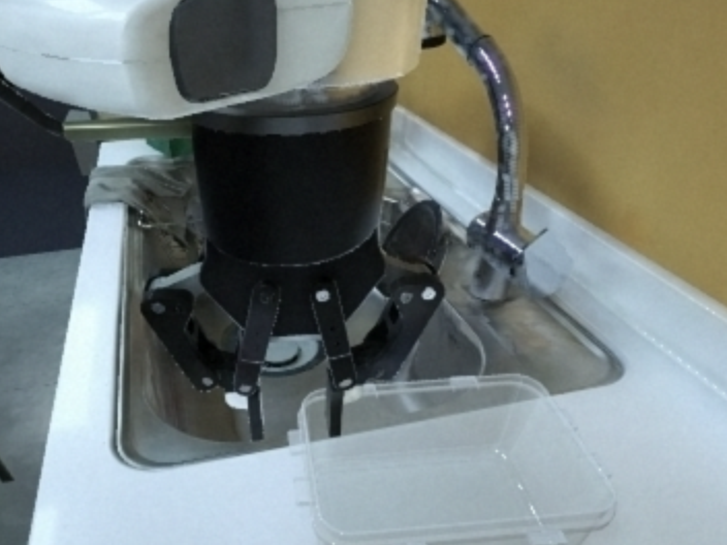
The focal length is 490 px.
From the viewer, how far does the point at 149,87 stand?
10.9 centimetres

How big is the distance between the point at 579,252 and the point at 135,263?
572 millimetres

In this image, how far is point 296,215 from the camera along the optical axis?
176mm

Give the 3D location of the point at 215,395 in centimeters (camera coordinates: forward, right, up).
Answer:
(70.1, -23.5, -19.5)

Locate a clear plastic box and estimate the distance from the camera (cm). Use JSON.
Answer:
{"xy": [409, 510], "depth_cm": 34.1}

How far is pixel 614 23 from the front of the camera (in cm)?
63.9

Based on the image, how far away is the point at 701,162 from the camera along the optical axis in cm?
54.6

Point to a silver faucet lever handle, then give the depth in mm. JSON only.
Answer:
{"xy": [546, 265], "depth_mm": 529}

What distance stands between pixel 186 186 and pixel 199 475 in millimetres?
742

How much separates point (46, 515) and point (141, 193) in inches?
25.65

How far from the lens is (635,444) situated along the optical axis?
430 mm

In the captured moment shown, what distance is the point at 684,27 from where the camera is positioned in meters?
0.57

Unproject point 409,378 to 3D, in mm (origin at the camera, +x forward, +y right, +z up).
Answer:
(745, 57, -174)

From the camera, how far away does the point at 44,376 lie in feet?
5.27

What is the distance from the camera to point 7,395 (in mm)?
1505
